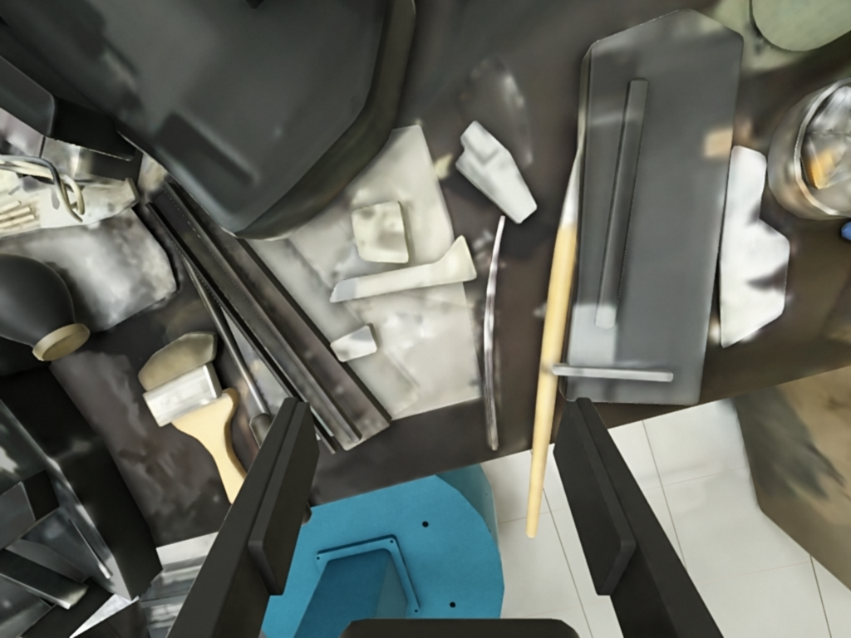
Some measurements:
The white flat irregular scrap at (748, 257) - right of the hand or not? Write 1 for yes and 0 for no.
1

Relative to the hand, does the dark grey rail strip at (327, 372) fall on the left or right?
Left.

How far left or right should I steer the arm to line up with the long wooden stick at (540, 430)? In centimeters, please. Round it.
Right by 8 centimeters.

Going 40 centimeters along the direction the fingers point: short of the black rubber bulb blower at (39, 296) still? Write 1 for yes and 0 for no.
0

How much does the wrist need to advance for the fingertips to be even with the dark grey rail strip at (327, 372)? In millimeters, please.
162 millimeters.

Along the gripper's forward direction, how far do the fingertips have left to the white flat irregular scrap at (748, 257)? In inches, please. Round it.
7 inches.

